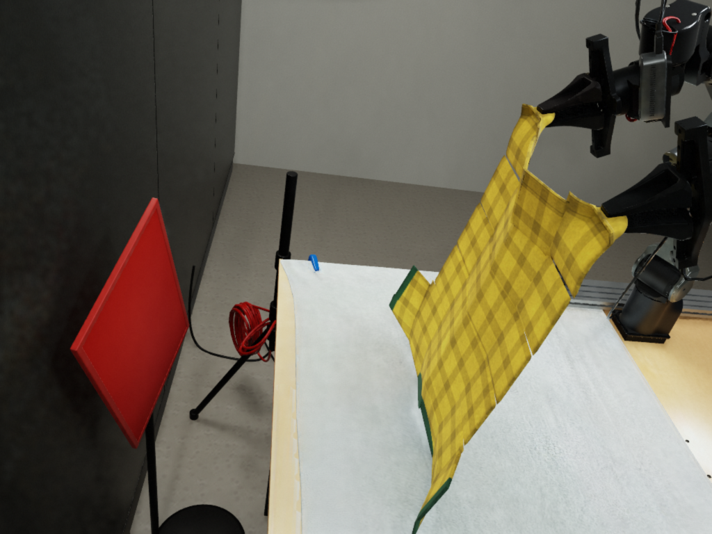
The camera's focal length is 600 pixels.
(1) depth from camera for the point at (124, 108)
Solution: Approx. 1.04 m.
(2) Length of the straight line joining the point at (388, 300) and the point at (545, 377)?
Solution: Approx. 0.32 m.
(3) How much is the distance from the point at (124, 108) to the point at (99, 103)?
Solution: Approx. 0.14 m.
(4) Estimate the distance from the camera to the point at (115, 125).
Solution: Approx. 1.00 m.
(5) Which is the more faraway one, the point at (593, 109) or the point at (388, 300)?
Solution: The point at (388, 300).
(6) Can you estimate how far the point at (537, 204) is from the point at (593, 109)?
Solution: Approx. 0.20 m.
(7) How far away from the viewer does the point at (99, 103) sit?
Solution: Approx. 0.91 m.
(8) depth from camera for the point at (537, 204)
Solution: Approx. 0.67 m.
